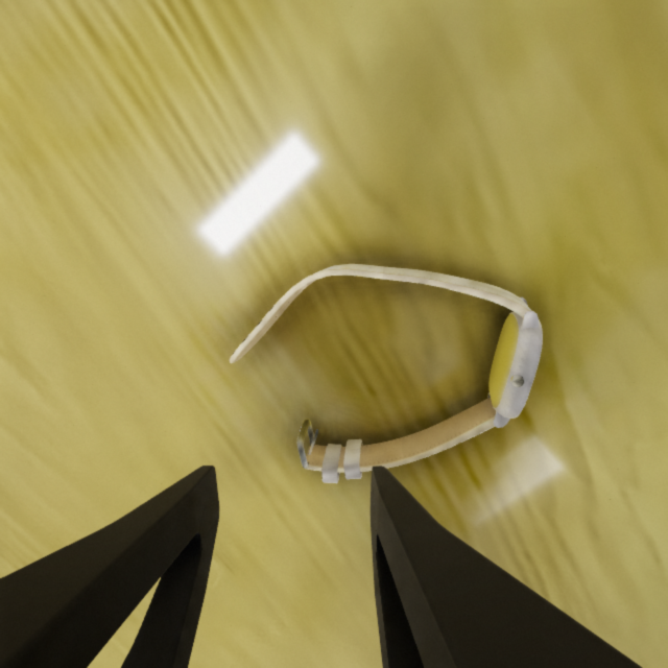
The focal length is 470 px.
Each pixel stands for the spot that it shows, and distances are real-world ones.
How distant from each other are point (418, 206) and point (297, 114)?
47mm

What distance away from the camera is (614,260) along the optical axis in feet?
0.517

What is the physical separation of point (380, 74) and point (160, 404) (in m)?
0.135

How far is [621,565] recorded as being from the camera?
19.9cm

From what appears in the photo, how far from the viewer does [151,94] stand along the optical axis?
142 mm

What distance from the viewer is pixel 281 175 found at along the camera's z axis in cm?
14.9

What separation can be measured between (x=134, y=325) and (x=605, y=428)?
0.178 metres

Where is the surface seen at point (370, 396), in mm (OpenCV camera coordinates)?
(13, 23, 174)

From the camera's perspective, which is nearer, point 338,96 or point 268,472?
point 338,96

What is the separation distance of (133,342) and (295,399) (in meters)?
0.062

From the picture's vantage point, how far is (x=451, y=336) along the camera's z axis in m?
0.167

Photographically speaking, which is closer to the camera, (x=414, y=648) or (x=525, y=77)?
(x=414, y=648)

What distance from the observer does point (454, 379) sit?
172mm

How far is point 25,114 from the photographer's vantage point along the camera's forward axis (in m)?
0.144

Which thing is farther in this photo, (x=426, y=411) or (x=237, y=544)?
(x=237, y=544)

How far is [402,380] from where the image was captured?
0.172m

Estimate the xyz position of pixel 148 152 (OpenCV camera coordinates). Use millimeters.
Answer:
(-58, -57, 147)
